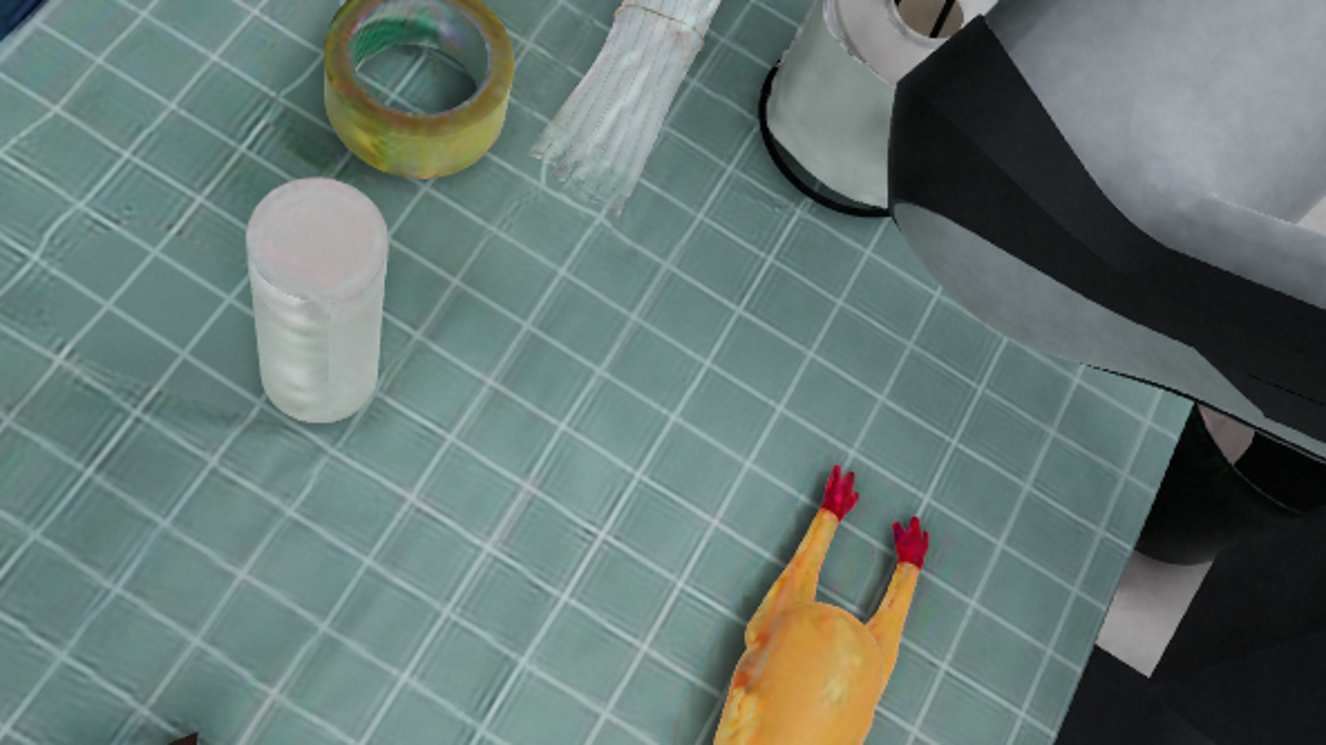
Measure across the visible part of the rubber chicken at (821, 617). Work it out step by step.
Real span ≈ 7.5 cm
Opposite edges: (762, 601), (900, 640)
Apparent span = √((900 − 762)² + (640 − 601)²) = 143 px
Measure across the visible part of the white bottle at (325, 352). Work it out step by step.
Real span ≈ 5.8 cm
Opposite edges: (259, 352), (380, 352)
Apparent span = 380 − 259 = 121 px
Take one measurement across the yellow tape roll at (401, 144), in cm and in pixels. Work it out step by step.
Real span ≈ 10.3 cm
Opposite edges: (324, 78), (511, 78)
Apparent span = 511 − 324 = 187 px
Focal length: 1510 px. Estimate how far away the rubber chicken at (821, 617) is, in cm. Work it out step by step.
Depth = focal length × real span ÷ apparent span = 1510 × 7.5 ÷ 143 = 79.2 cm
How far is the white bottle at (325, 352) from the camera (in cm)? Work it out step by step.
Depth = focal length × real span ÷ apparent span = 1510 × 5.8 ÷ 121 = 72.4 cm
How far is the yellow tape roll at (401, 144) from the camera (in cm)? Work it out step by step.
Depth = focal length × real span ÷ apparent span = 1510 × 10.3 ÷ 187 = 83.2 cm
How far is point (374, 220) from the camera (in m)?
0.666
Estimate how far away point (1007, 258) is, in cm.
36.7
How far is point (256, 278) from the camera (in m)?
0.654
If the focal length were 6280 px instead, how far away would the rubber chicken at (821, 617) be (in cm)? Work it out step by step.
Depth = focal length × real span ÷ apparent span = 6280 × 7.5 ÷ 143 = 329.4 cm
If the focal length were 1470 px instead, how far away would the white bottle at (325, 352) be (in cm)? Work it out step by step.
Depth = focal length × real span ÷ apparent span = 1470 × 5.8 ÷ 121 = 70.5 cm
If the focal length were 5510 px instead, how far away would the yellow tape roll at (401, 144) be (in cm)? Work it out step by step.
Depth = focal length × real span ÷ apparent span = 5510 × 10.3 ÷ 187 = 303.5 cm
